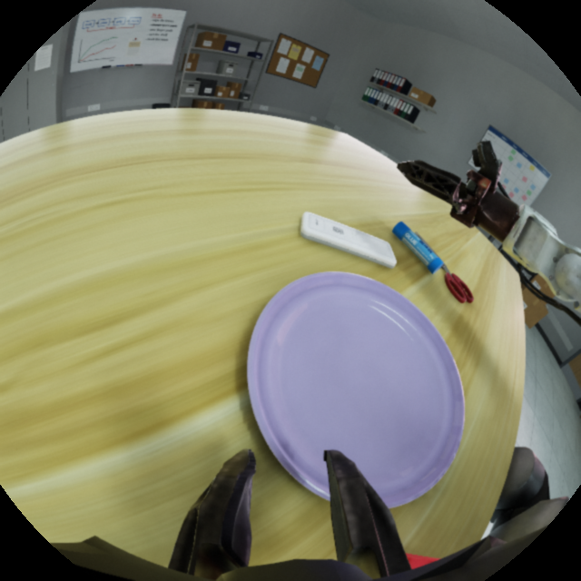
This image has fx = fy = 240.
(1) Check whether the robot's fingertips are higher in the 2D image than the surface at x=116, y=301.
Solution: No.
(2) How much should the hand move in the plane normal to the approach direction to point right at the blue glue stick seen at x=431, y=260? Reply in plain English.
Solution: The in-plane displacement from the gripper axis to the blue glue stick seen at x=431, y=260 amounts to 214 mm right and 77 mm up.
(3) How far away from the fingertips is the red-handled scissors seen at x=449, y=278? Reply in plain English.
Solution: Around 367 mm to the red-handled scissors seen at x=449, y=278.
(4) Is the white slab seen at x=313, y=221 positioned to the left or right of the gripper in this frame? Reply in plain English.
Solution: Should be right.
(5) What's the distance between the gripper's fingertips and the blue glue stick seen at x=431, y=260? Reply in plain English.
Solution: 337 mm.
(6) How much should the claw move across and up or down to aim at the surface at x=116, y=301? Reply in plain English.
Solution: Translate 132 mm left and 51 mm up.
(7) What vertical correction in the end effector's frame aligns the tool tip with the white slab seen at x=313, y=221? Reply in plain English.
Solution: The gripper's vertical error to the white slab seen at x=313, y=221, expressed in its own frame, is 120 mm up.
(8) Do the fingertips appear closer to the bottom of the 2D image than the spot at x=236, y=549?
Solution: No.
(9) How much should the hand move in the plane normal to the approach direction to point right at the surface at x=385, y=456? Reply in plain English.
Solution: Just 66 mm right and 53 mm down.
